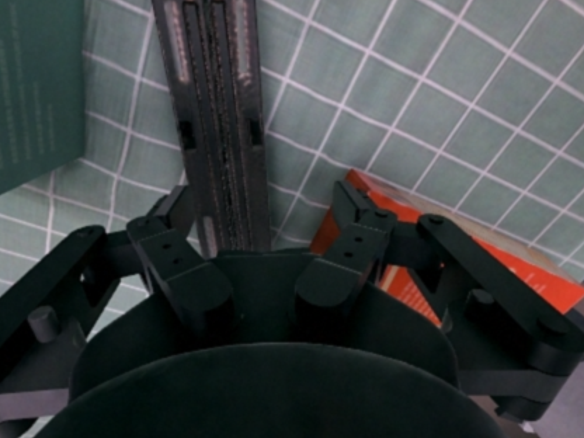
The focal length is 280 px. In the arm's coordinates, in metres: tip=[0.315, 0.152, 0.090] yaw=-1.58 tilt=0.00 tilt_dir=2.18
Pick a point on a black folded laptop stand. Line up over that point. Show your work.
Black folded laptop stand: at (202, 153)
Where the gripper would land: (262, 167)
Offset right in the picture: about -0.043 m
Offset up in the picture: about 0.011 m
Picture right, in the arm's axes = (cos(yaw), sin(yaw)) = (cos(-1.58), sin(-1.58)) = (-0.009, -1.000)
Picture up, in the arm's axes = (-sin(yaw), cos(yaw)) = (1.000, -0.009)
Move = offset right * picture right + offset up * picture up = -0.043 * (-0.009, -1.000) + 0.011 * (1.000, -0.009) = (0.011, 0.043) m
Goal = tip + move = (0.315, 0.152) + (0.011, 0.043) = (0.326, 0.195) m
Distance to move = sqrt(0.011^2 + 0.043^2) = 0.044 m
Lined up before moving (within 0.02 m)? 0.044 >= 0.02, so no
